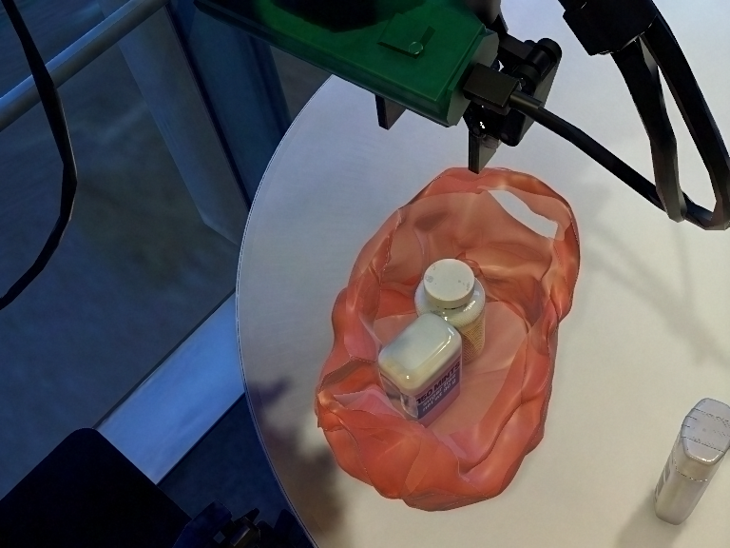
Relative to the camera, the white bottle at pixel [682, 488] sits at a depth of 57.2 cm.
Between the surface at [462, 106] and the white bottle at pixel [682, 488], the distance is 36.1 cm.
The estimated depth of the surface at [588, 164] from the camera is 83.7 cm.
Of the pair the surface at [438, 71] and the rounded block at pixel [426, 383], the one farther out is the rounded block at pixel [426, 383].
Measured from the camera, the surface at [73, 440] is 74.7 cm away.
